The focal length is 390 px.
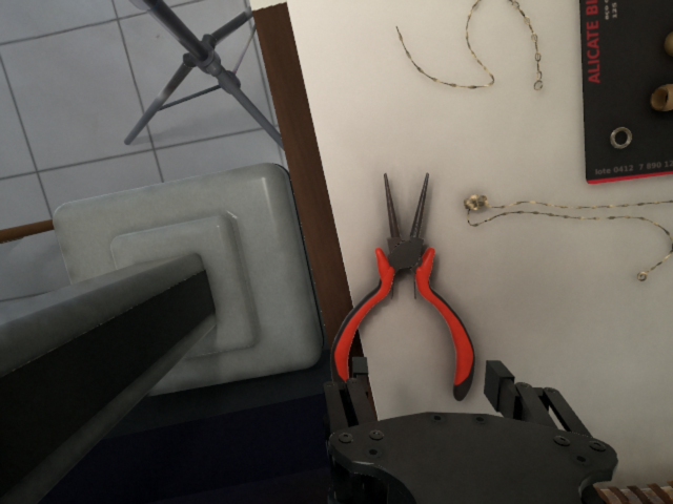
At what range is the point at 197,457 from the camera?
691 mm

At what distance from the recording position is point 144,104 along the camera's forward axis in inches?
44.35

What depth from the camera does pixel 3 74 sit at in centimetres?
112.1

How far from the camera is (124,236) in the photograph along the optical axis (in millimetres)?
839

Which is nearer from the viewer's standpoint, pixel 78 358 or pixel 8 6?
pixel 78 358

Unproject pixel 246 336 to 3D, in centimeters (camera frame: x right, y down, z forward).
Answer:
(-19.8, 18.7, 85.5)

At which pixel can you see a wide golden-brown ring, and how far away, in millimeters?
(661, 93), 216 millimeters

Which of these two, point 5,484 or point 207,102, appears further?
point 207,102

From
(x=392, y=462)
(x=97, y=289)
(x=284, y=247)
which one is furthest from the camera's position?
(x=284, y=247)

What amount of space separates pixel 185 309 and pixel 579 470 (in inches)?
26.89

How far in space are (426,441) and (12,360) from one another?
399mm

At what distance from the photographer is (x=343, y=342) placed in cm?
23.6

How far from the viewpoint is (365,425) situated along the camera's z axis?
0.435ft

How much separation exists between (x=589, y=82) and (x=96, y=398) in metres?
0.542

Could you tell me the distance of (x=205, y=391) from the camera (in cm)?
103.5

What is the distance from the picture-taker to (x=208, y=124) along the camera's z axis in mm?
1131

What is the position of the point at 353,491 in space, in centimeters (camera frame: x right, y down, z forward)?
(0.6, 8.0, 12.9)

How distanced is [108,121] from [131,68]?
16.6 cm

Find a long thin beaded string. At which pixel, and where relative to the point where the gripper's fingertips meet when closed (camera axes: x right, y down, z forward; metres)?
(481,201), offset (0.040, -0.092, 0.032)
